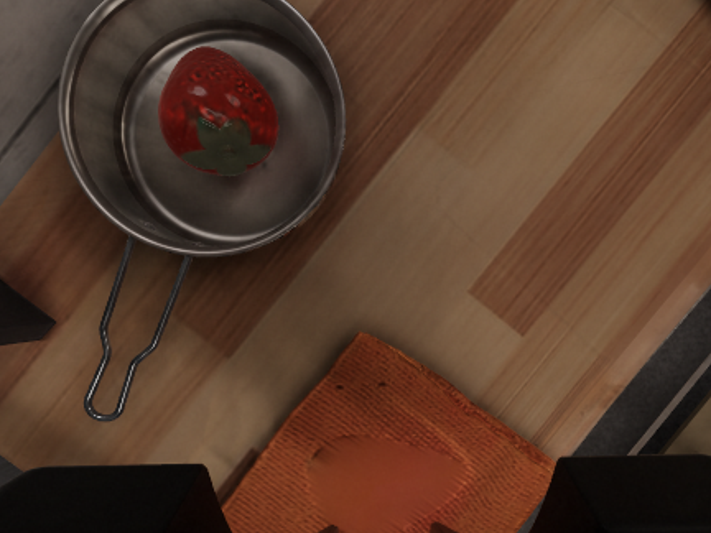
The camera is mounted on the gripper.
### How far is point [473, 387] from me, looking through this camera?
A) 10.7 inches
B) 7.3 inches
B

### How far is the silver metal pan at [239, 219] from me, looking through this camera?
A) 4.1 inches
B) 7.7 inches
B

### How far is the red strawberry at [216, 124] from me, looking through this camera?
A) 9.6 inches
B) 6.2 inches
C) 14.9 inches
B

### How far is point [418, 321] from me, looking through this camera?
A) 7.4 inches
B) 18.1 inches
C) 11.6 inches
A

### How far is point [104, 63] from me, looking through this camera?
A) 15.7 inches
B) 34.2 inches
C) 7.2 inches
C

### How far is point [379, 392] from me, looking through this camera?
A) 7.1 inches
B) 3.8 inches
A

